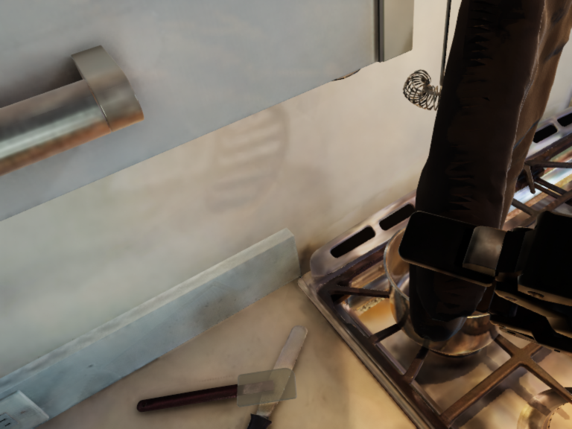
### Distance of the coiled wire utensil at (427,88) relative to point (153,24)?
a. 213 millimetres
b. 111 millimetres
a

### Report the depth value at the coiled wire utensil at (427,88).
a. 548 millimetres
b. 300 millimetres
b

### What's the z-distance of the dark handled utensil at (269,383) from the camera?
a. 609 millimetres
b. 1017 millimetres
c. 1698 millimetres
a

### Point (64,159) closer than 80 millimetres to the lens?
a. No
b. Yes
a

### From where this photo was taken, how far away is point (418,287)?
a. 204 millimetres
b. 105 millimetres
a

### Tell me how far into the scene point (499,255) sits, measured from the camera.
a. 153 millimetres
b. 83 millimetres
a

### Which is nearest the camera out of point (153,24) and point (495,170)?
a. point (495,170)
b. point (153,24)
b

### Out of point (488,54) and point (453,405), which is closer in?
a. point (453,405)
b. point (488,54)
b

